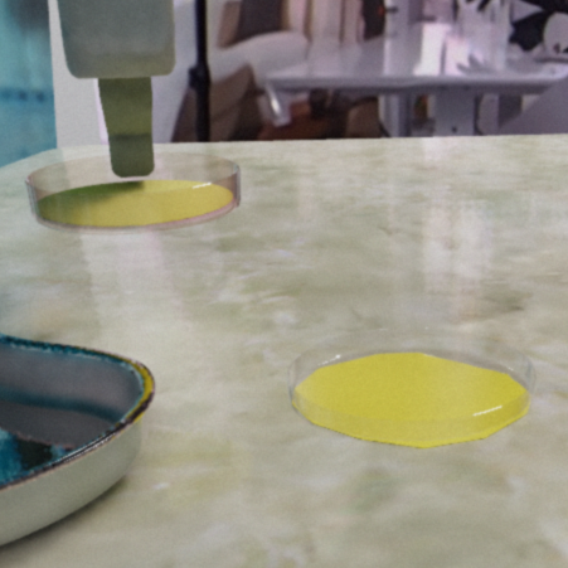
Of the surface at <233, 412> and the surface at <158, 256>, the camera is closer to the surface at <233, 412>.
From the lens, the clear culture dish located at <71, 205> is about 12.9 inches away.
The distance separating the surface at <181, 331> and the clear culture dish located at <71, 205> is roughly 3.5 inches.
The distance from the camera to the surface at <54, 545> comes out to 9.3 inches.
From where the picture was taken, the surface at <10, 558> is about 9.1 inches away.
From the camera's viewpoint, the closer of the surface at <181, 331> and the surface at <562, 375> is the surface at <562, 375>.
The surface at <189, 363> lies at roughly 14.2 inches from the camera.
